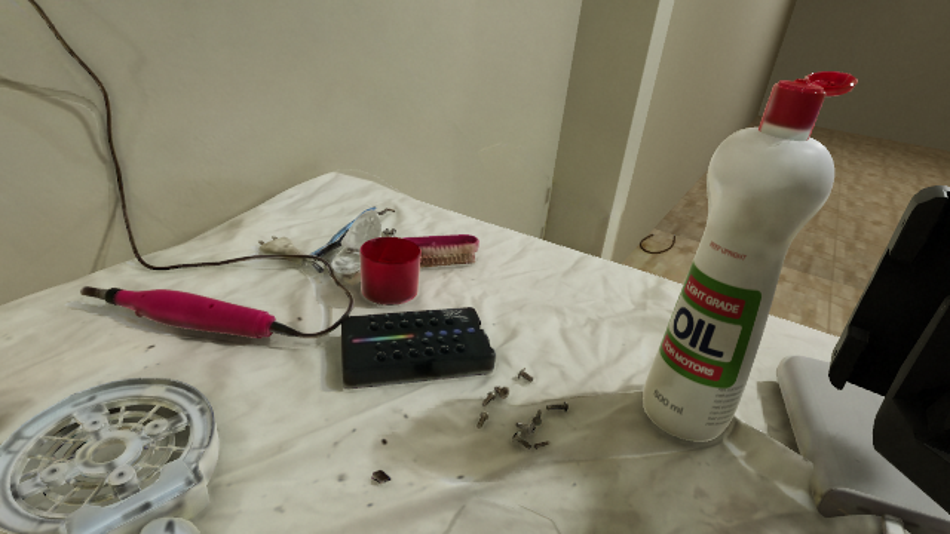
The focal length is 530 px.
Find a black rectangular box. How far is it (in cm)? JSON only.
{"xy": [391, 335], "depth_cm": 42.1}
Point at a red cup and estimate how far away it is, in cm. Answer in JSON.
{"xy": [389, 258], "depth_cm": 52.8}
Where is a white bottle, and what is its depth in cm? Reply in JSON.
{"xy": [693, 398], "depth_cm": 35.7}
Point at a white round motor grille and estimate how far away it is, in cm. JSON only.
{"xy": [183, 502], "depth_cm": 28.2}
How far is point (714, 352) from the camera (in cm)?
34.2
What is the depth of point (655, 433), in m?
0.381
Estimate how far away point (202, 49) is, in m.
0.554
